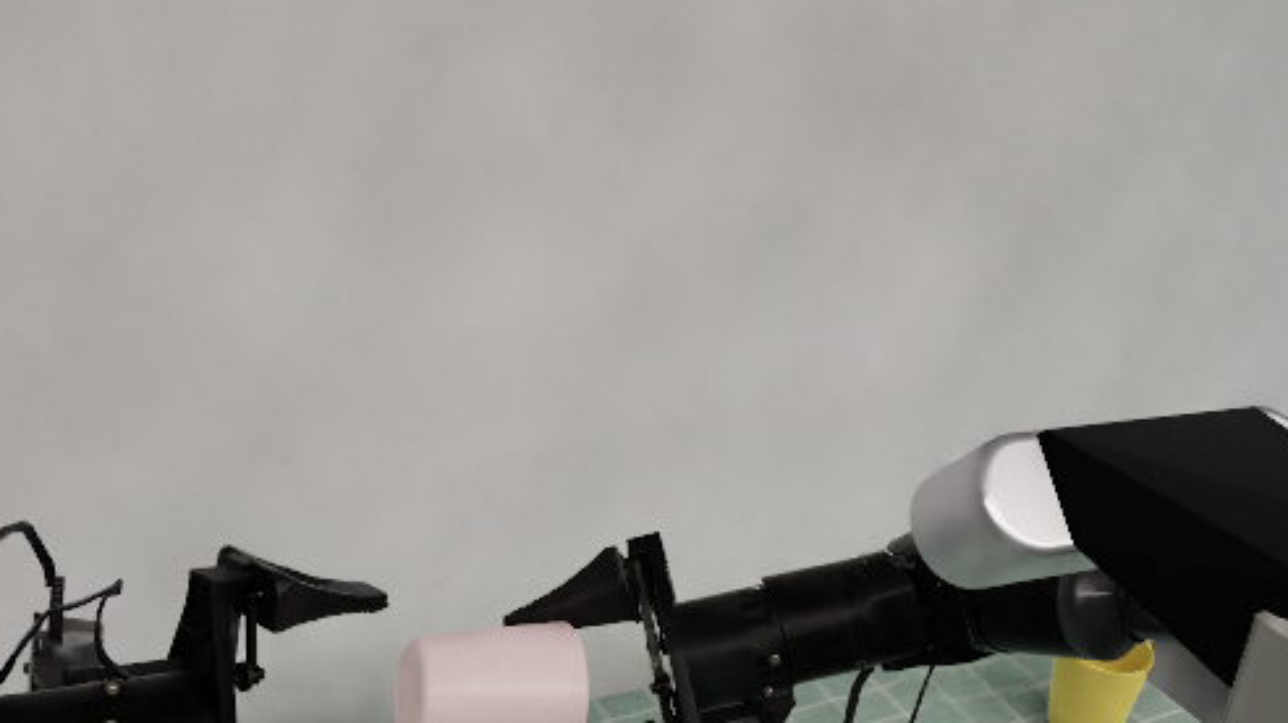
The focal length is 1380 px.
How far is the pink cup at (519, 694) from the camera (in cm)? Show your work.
Actual size ≈ 9.9 cm
Edges: (395, 705), (588, 688)
Size in the image = sqrt((588 - 395)^2 + (705 - 688)^2) = 194 px
Distance = focal length * actual size / size in the image = 1380 * 9.9 / 194 = 70.4 cm
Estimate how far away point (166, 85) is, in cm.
77.8
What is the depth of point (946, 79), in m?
1.005
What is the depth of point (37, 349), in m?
0.813
